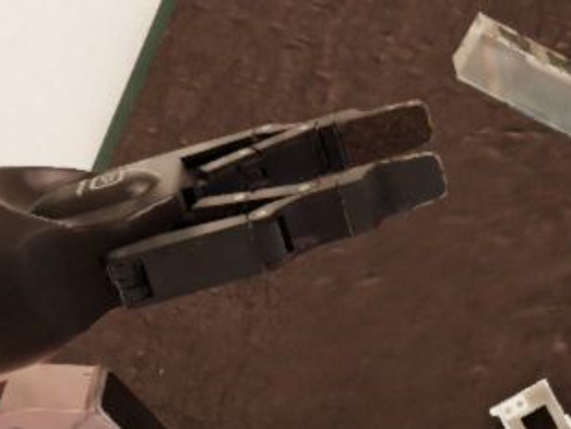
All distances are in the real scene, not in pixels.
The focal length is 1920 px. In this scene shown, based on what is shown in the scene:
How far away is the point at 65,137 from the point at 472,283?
0.823ft

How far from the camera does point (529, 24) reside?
98.8 centimetres

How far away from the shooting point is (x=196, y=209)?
69.5cm

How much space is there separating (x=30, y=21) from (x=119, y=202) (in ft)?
1.33

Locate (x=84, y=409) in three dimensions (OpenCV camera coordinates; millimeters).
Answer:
(-75, 73, 727)

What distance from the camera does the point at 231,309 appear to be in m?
0.99

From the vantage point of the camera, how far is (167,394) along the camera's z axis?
0.99 meters

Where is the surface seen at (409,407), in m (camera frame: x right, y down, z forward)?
(0.062, 0.097, 0.960)

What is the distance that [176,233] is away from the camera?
0.67 metres

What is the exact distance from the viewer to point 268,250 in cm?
66.5

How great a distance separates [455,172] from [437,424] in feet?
0.42

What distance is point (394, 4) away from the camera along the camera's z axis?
3.307ft

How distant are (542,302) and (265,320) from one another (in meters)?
0.14

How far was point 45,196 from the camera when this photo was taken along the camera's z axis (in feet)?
2.37

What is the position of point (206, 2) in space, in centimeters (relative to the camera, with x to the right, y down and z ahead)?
(-4.3, -11.4, 103.4)

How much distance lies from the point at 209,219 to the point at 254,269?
0.04 meters

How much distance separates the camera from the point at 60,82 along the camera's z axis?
1.08 metres

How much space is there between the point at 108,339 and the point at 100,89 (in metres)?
0.15
